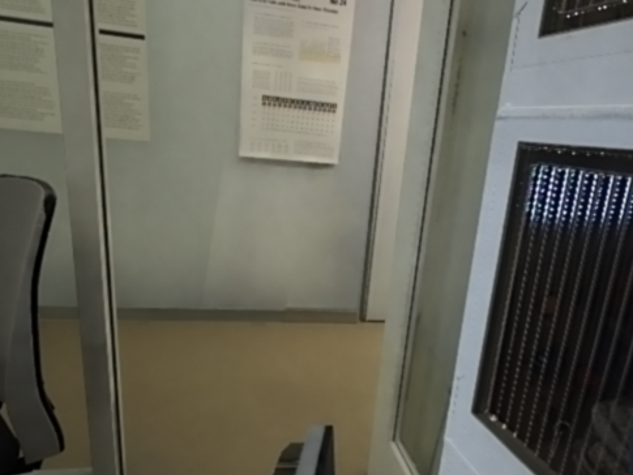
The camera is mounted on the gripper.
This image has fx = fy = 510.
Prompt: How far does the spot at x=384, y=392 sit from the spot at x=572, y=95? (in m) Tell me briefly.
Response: About 1.47 m.

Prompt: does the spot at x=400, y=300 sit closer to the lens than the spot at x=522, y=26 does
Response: No.

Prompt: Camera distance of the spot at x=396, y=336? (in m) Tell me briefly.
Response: Roughly 1.55 m.

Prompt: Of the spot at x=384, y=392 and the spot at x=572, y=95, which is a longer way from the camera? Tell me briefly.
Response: That would be the spot at x=384, y=392.

